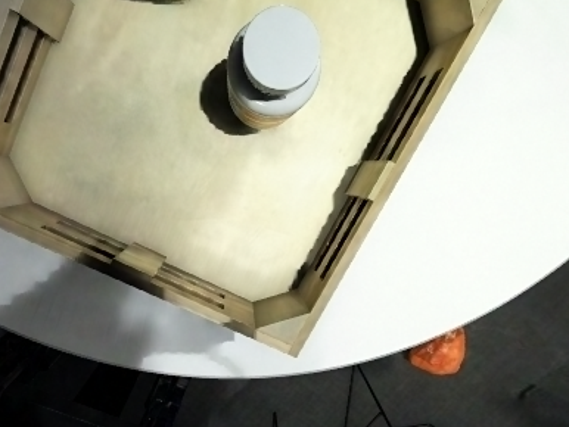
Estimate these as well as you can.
the spot at pixel [438, 100] range from camera (inches): 9.5
the white cylinder seen at [288, 41] or the spot at pixel [43, 287] nearer camera: white cylinder seen at [288, 41]
depth at the spot at pixel [355, 90] (inches): 11.1
the spot at pixel [238, 58] camera depth (inches): 7.5
camera distance difference the spot at pixel [319, 332] vs the spot at pixel [78, 211] (inches): 2.2
lens-to-spot at pixel [46, 109] distance (inches): 9.6
